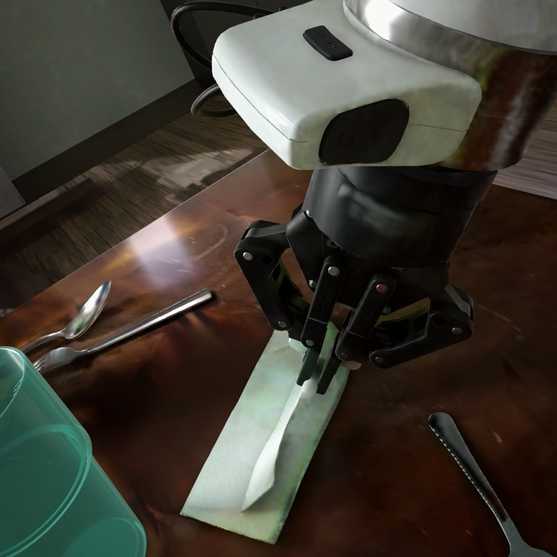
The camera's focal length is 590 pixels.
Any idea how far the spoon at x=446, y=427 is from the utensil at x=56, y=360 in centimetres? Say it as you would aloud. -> thirty-four centimetres
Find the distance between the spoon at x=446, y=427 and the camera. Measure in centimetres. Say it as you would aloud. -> thirty-three centimetres
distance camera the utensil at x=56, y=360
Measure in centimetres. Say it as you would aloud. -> fifty-one centimetres
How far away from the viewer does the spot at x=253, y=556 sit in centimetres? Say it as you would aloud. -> thirty-one centimetres
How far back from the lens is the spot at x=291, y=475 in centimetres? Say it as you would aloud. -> thirty-four centimetres
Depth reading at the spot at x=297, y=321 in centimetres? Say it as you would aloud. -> thirty-three centimetres
